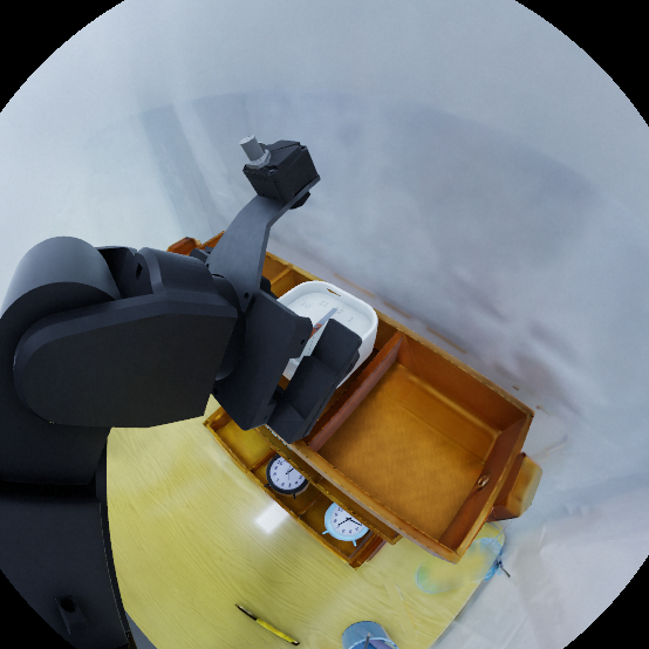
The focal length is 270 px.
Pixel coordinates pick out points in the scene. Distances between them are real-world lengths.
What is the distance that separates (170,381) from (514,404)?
0.742ft

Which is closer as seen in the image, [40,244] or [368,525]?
[40,244]

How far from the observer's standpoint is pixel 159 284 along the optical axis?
8.3 cm

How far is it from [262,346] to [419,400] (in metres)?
0.166

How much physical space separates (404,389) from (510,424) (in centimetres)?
10.4

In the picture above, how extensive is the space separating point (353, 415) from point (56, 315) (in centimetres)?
21.5

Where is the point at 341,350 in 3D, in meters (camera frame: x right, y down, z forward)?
(0.008, 0.013, 0.131)

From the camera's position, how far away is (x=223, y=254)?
0.133 m

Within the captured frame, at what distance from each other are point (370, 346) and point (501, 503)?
15.8cm

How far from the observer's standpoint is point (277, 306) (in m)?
0.116

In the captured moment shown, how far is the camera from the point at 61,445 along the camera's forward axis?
0.061m

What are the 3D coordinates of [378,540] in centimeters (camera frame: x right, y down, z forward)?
(10.3, 39.5, 37.8)

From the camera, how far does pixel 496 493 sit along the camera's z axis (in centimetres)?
13.1

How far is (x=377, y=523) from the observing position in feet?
0.903

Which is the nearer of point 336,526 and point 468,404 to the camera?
point 468,404

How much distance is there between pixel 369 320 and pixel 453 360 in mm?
79

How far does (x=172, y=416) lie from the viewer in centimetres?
9.5

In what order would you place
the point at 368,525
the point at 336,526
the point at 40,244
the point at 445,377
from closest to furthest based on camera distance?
the point at 40,244
the point at 445,377
the point at 368,525
the point at 336,526

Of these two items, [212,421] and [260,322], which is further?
[212,421]

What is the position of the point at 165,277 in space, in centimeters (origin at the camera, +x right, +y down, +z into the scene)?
(-5.8, -1.8, 8.6)

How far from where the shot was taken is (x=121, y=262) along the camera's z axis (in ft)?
0.346

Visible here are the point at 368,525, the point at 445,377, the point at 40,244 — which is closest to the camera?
the point at 40,244

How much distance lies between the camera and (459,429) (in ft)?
0.673
